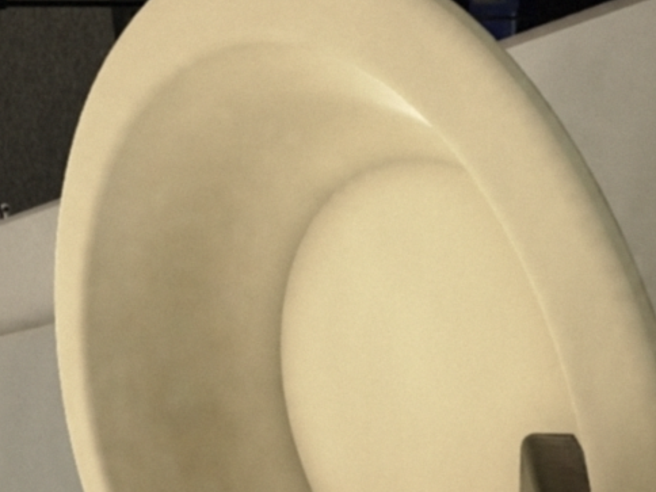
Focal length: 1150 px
Depth to the surface at (220, 11), please.
a: 39 cm
b: 18 cm
c: 84 cm
d: 8 cm
b
Depth to the surface at (18, 461), please.
a: 81 cm
b: 126 cm
c: 197 cm
d: 52 cm
d
Depth to the surface at (350, 476), please.
a: 23 cm
b: 13 cm
c: 39 cm
a
Depth to the surface at (159, 151), please.
a: 21 cm
b: 42 cm
a
